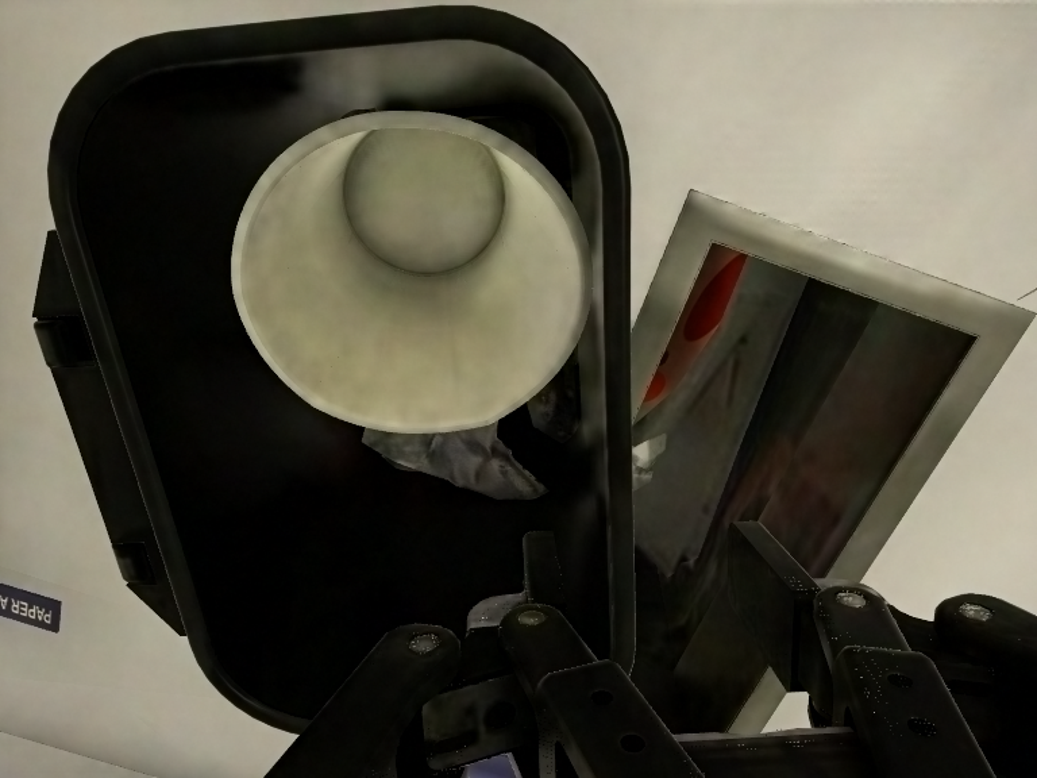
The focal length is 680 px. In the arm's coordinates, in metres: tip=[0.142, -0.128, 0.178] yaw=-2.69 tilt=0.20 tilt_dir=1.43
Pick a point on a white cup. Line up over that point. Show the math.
White cup: pixel (448, 258)
Spot straight below the gripper: (607, 342)
Offset right in the picture ≈ -0.065 m
Offset up in the picture ≈ 0.052 m
Picture right, in the arm's axes = (cos(yaw), sin(yaw)) = (cos(-2.69), sin(-2.69)) = (-0.900, -0.436)
Picture up, in the arm's axes = (-sin(yaw), cos(yaw)) = (0.436, -0.900)
Move = offset right × picture right + offset up × picture up = -0.065 × (-0.900, -0.436) + 0.052 × (0.436, -0.900) = (0.081, -0.018) m
Goal = tip + move = (0.142, -0.128) + (0.081, -0.018) = (0.223, -0.146) m
Length of the move = √(0.081² + (-0.018)²) = 0.083 m
Already lined up (within 0.02 m)? 0.083 ≥ 0.02, so no
